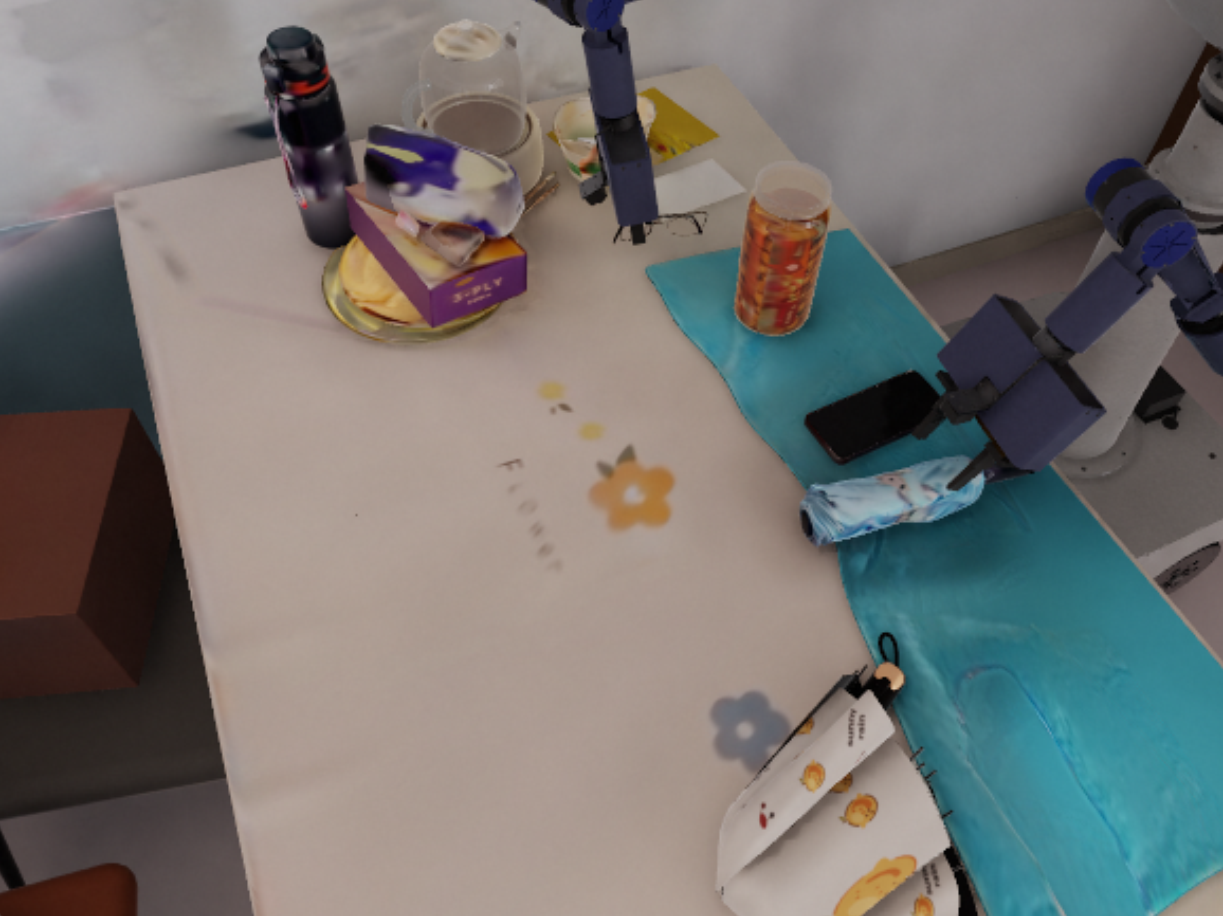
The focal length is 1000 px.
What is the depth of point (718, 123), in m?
1.57
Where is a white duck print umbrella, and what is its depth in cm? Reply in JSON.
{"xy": [805, 881], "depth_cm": 77.5}
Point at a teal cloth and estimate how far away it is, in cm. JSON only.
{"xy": [1033, 597], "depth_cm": 106.4}
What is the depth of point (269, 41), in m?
1.14
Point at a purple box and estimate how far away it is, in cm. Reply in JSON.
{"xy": [483, 276], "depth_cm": 120.9}
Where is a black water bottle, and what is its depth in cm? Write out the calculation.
Pixel: (303, 121)
Edge pixels: (281, 27), (345, 245)
Size in pixels = √((345 − 281)² + (245 − 27)²) = 227 px
Real size ≈ 28.4 cm
Depth = focal length × real size / size in pixels = 1000 × 28.4 / 227 = 125.1 cm
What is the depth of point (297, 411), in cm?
117.1
